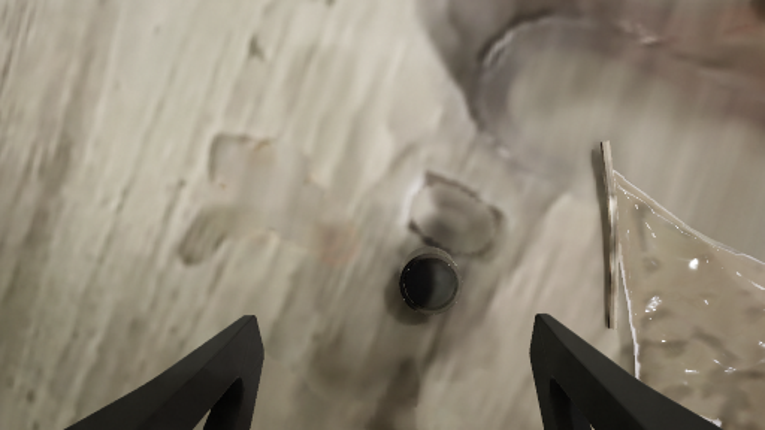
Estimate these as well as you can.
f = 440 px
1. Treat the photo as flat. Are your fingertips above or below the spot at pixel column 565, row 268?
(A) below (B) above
A
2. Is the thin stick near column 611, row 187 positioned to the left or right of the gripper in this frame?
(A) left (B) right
B
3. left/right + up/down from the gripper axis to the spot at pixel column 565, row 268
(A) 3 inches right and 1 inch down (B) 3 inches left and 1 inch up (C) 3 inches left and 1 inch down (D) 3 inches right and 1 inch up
A
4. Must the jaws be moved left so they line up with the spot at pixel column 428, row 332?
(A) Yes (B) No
B
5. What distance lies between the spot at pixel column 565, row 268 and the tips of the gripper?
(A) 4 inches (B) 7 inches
A
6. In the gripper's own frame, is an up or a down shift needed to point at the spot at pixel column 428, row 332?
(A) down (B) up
A
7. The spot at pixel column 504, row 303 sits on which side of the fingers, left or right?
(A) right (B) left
A
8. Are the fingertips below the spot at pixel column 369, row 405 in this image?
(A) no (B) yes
A
